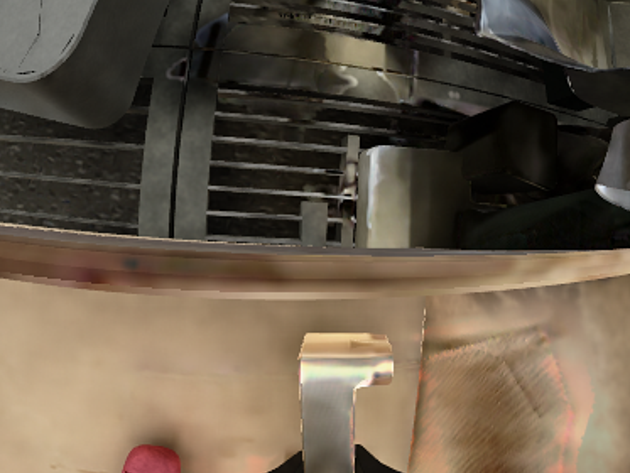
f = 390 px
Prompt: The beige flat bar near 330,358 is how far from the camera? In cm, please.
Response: 12.2cm

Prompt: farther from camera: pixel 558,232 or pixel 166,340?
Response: Pixel 558,232

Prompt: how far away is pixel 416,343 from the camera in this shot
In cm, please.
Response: 18.1cm

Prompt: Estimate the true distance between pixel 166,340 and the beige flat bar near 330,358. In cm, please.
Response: 7.7cm

